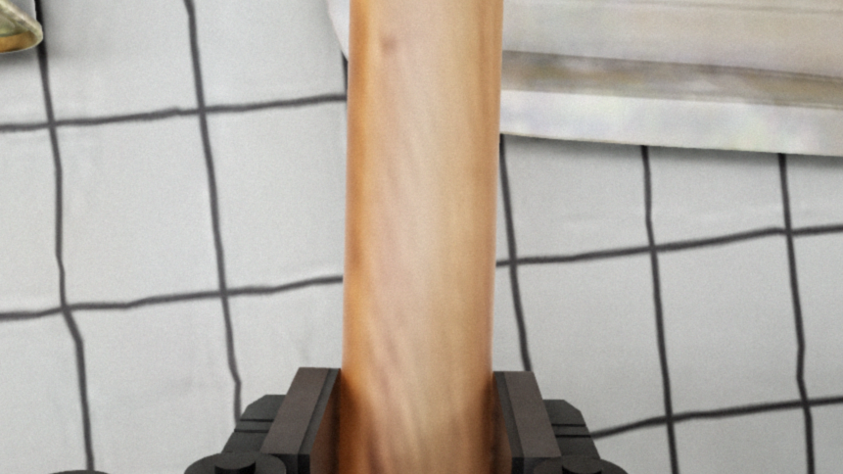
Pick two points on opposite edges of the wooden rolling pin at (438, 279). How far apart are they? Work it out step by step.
Physical size ~ 2.5 cm
Edge pixels: (343, 278), (495, 281)
Apparent size = sqrt((495 - 343)**2 + (281 - 278)**2) = 152 px
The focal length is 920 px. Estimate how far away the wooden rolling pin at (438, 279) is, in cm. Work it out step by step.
Depth = focal length * physical size / apparent size = 920 * 2.5 / 152 = 15.1 cm
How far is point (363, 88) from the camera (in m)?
0.145
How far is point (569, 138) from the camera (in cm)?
22.7
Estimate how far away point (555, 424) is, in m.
0.142
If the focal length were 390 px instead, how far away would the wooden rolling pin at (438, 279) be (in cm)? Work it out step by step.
Depth = focal length * physical size / apparent size = 390 * 2.5 / 152 = 6.4 cm
